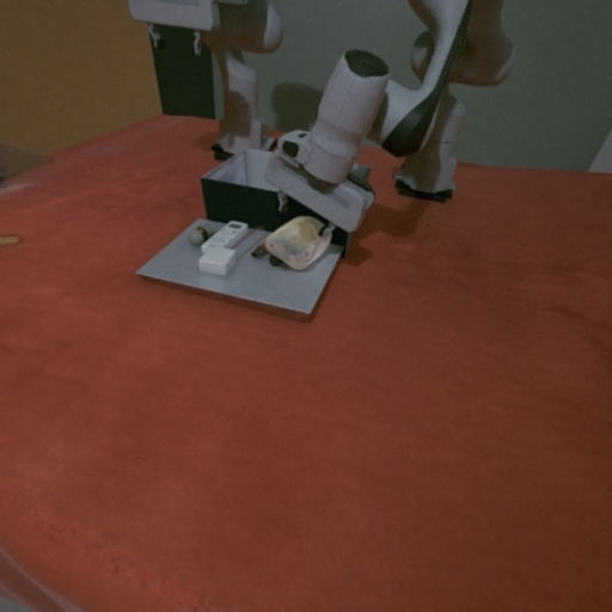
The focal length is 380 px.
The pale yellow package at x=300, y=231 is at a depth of seventy-three centimetres.
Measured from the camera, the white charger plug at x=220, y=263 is seventy-two centimetres away.
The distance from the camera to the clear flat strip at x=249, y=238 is eighty centimetres.
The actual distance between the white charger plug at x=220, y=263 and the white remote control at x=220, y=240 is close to ten centimetres.
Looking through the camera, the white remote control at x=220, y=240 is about eighty-one centimetres away.
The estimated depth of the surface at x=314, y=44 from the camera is two hundred eighteen centimetres.
